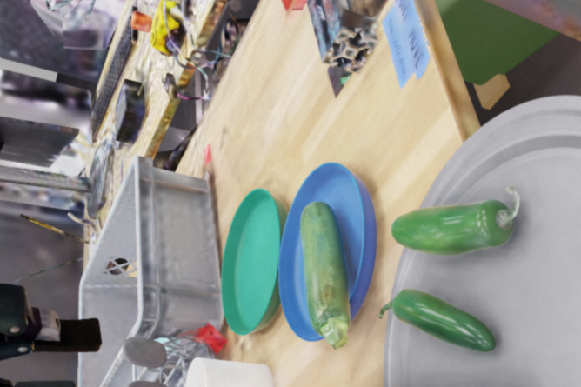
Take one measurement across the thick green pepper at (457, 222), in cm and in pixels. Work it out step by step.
Physical span: about 3.8 cm
Opposite edges: (452, 204), (465, 253)
Apparent span = sqrt((465 - 452)^2 + (253 - 204)^2) = 51 px
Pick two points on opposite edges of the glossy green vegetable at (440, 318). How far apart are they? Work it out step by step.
Physical span: about 2.9 cm
Opposite edges: (434, 337), (447, 301)
Apparent span = sqrt((447 - 434)^2 + (337 - 301)^2) = 38 px
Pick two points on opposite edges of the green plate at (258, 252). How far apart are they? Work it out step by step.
Physical span: about 18.5 cm
Opposite edges: (247, 333), (258, 188)
Apparent span = sqrt((258 - 247)^2 + (333 - 188)^2) = 145 px
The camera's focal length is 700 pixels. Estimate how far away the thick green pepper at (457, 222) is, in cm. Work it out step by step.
Distance from the camera = focal length * physical span / apparent span = 700 * 3.8 / 51 = 52.2 cm
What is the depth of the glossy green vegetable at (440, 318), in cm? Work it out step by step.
Distance from the camera = focal length * physical span / apparent span = 700 * 2.9 / 38 = 53.4 cm
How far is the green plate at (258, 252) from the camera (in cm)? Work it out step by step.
Distance from the camera = focal length * physical span / apparent span = 700 * 18.5 / 145 = 89.3 cm
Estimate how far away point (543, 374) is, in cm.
46.9
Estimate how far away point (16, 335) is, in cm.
40.2
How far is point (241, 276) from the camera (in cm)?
94.7
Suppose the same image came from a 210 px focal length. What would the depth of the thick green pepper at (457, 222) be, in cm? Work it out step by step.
Distance from the camera = focal length * physical span / apparent span = 210 * 3.8 / 51 = 15.6 cm
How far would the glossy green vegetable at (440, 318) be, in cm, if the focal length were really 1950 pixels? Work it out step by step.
Distance from the camera = focal length * physical span / apparent span = 1950 * 2.9 / 38 = 148.8 cm
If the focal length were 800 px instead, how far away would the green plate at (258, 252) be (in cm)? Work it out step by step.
Distance from the camera = focal length * physical span / apparent span = 800 * 18.5 / 145 = 102.1 cm
